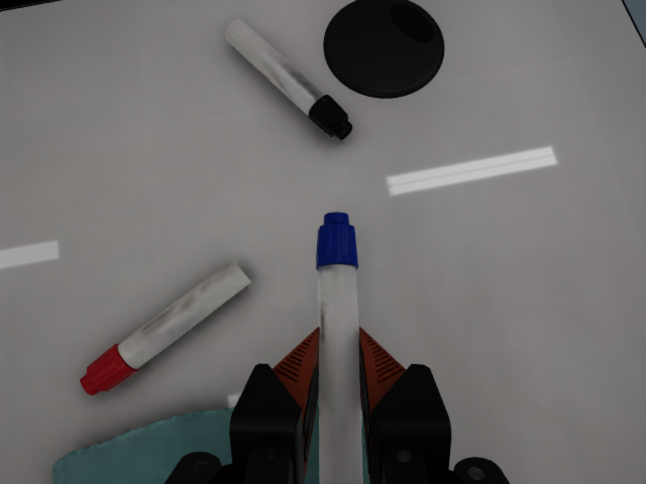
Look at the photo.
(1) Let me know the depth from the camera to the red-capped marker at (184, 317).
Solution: ~25.0 centimetres.
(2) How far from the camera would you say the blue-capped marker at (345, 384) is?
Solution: ~18.1 centimetres.
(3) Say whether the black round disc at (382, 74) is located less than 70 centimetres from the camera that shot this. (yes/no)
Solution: Yes.
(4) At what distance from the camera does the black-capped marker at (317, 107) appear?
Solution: ~28.4 centimetres.
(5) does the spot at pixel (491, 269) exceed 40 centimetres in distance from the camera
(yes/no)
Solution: No.
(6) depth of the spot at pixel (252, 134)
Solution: ~30.2 centimetres.
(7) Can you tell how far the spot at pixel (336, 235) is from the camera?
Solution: ~20.0 centimetres.
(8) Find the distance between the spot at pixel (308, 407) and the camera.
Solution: ~14.7 centimetres.
